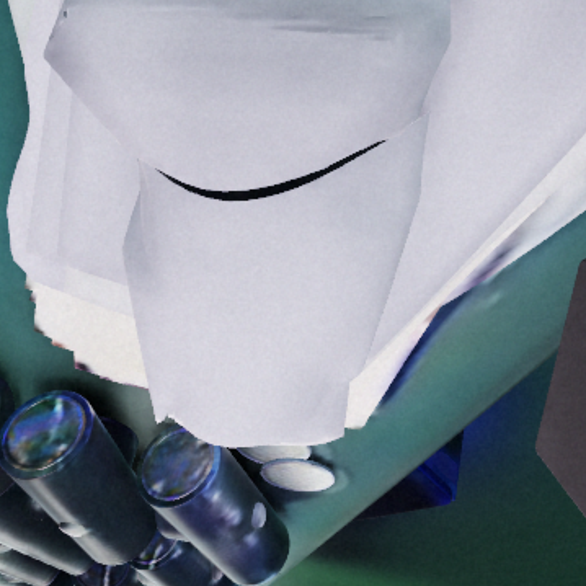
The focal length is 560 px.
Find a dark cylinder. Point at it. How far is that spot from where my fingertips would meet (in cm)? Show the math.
Where the fingertips would meet: pixel (229, 366), depth ≈ 7.0 cm
Dark cylinder: pixel (48, 426), depth ≈ 26.5 cm
Ahead = object depth - fingertip depth = 26.5 - 7.0 = 19.5 cm
Right of the fingertips ≈ -8.6 cm
Down from the fingertips ≈ 4.4 cm
Straight-line distance = √(ahead² + right² + down²) = √(19.5² + (-8.6)² + 4.4²) = 21.8 cm
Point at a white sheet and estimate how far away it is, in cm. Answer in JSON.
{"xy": [41, 247], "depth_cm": 20.4}
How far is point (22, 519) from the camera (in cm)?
35.0
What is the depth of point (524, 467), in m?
1.72
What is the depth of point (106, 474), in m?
0.28
